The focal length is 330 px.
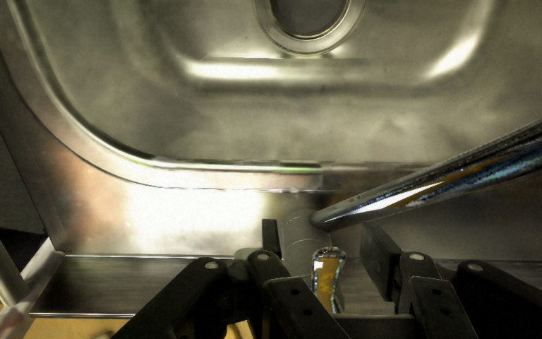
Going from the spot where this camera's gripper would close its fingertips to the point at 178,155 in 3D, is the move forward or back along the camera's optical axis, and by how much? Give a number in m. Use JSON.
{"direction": "forward", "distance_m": 0.117}

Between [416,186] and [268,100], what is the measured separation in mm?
224

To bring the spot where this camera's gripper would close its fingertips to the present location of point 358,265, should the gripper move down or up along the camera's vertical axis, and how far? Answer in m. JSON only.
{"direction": "down", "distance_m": 0.064}

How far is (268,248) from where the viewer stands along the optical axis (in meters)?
0.133

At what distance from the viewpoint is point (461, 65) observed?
0.369m

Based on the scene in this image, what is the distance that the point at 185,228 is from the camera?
324mm

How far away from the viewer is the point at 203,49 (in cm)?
37.2

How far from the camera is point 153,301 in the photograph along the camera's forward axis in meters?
0.094

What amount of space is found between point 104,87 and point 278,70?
184 millimetres

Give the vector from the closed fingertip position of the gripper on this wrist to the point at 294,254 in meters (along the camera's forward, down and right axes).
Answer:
(0.099, 0.034, -0.004)

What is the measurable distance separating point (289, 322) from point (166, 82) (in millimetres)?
340

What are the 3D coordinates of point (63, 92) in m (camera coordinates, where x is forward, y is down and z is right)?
(0.250, -0.058, -0.156)

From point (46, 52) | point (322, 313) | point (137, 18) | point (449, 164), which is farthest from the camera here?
point (137, 18)

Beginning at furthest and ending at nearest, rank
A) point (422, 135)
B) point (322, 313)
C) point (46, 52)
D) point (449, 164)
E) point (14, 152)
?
1. point (422, 135)
2. point (14, 152)
3. point (46, 52)
4. point (449, 164)
5. point (322, 313)

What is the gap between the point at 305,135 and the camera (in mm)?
320

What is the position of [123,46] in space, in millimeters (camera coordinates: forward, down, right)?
(336, -124, -149)

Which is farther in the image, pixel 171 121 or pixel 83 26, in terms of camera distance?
pixel 171 121

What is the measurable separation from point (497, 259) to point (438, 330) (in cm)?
34.1

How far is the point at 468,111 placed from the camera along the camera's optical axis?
13.26 inches

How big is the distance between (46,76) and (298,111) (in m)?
0.225

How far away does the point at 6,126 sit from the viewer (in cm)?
26.3

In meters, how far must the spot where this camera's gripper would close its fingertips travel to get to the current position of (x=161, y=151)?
0.175

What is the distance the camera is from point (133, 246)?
0.338 m

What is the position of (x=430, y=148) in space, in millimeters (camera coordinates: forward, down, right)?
(304, -19, 146)

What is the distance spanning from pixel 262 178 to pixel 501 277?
0.197 metres

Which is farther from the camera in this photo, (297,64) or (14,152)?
(297,64)

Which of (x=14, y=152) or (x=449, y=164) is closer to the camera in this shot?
(x=449, y=164)
